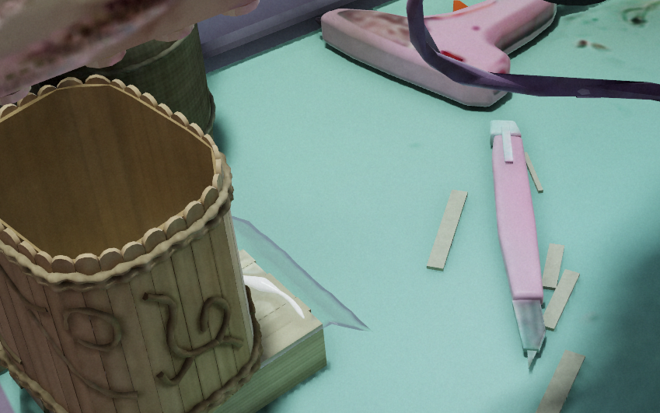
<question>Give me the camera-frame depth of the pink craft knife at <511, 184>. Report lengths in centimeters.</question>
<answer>67.6cm.</answer>
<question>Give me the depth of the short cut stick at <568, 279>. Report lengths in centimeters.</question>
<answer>63.7cm.</answer>
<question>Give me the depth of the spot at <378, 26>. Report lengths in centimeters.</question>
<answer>75.6cm.</answer>
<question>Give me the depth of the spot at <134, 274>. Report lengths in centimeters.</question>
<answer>48.0cm.</answer>
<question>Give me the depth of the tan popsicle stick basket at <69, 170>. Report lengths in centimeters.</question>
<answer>57.7cm.</answer>
